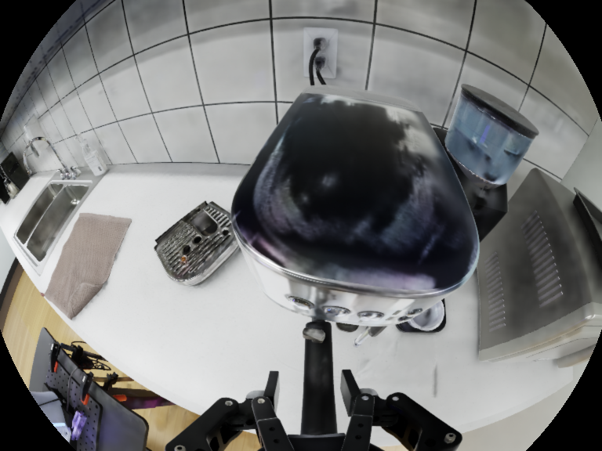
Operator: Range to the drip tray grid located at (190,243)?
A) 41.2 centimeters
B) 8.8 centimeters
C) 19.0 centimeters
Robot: A
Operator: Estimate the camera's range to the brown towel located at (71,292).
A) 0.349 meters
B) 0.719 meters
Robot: A
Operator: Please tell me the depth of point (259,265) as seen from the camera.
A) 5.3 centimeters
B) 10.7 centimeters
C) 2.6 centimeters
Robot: B
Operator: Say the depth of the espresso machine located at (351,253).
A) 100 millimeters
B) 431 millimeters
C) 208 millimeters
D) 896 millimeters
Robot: A
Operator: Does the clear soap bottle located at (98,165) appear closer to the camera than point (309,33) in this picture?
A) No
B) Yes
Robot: A
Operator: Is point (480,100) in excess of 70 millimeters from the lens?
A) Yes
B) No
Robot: A
